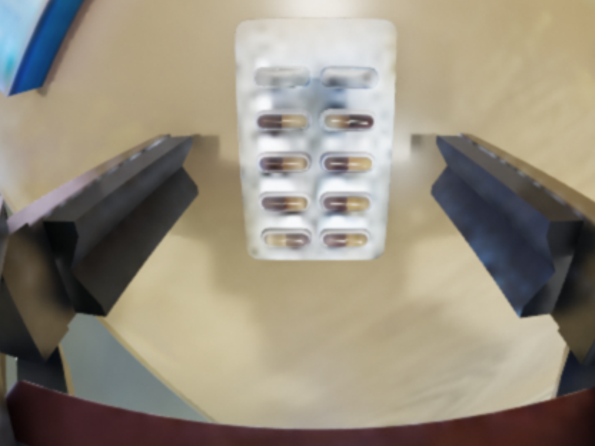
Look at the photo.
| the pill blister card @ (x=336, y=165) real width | 2.4 inches |
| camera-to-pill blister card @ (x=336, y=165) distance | 5.3 inches |
